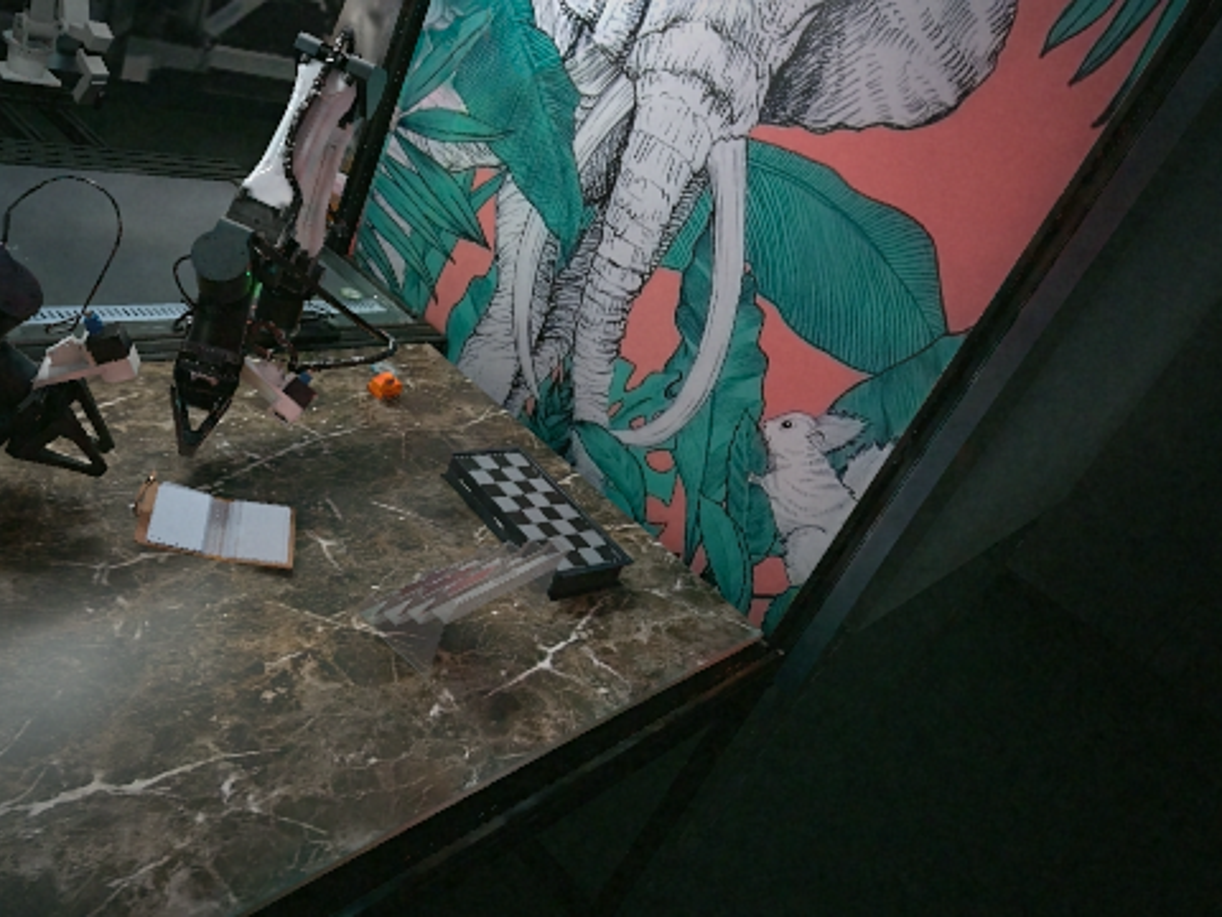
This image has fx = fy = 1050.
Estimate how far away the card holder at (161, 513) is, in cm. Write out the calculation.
True size ~ 16.2 cm
Edges: (135, 505), (292, 544)
Apparent size = sqrt((292 - 135)**2 + (544 - 505)**2) = 162 px
Depth = focal length * true size / apparent size = 1050 * 16.2 / 162 = 105.0 cm
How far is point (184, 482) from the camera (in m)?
1.140
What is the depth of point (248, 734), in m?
0.892
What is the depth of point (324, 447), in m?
1.308
